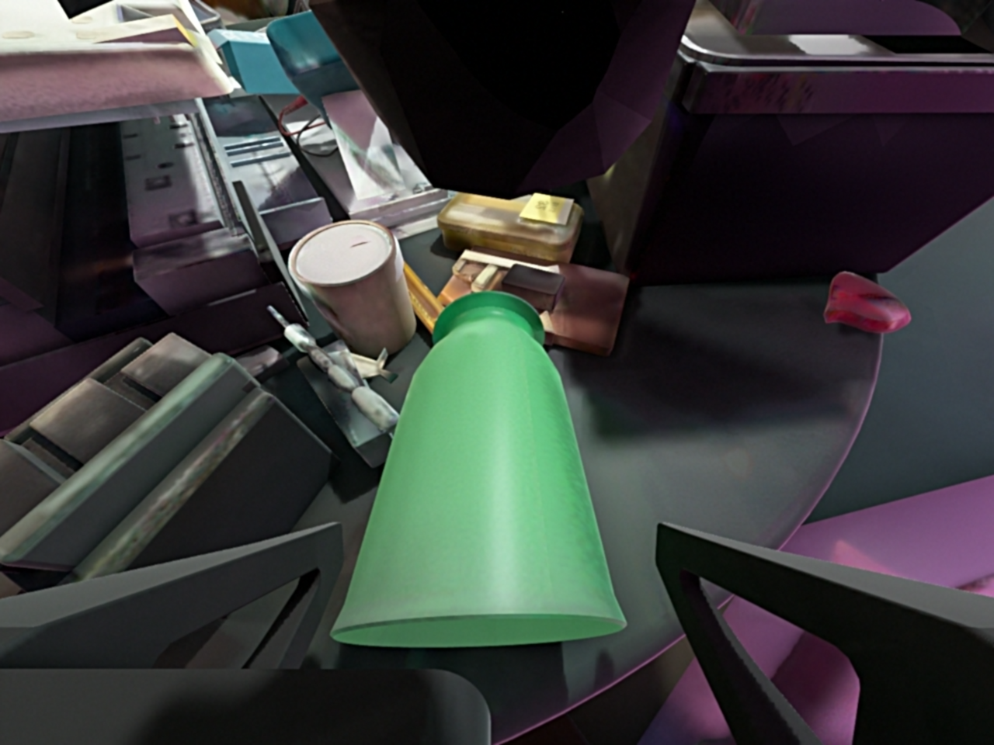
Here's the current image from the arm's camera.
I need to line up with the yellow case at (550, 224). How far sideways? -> 3.9 cm to the right
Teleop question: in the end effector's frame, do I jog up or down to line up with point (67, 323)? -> Up
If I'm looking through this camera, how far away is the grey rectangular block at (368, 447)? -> 16.0 cm
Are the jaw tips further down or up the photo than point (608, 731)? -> Up
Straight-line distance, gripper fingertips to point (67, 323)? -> 22.5 cm
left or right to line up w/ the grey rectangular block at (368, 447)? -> Left
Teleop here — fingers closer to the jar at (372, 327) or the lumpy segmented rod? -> The lumpy segmented rod
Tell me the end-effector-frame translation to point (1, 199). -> 23.0 cm to the left, 12.7 cm up, 6.7 cm forward
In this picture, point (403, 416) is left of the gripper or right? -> Left
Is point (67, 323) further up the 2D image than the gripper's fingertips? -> Yes
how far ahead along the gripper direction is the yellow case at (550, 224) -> 16.8 cm
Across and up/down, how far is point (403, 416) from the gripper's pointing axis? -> 3.4 cm to the left, 3.6 cm up
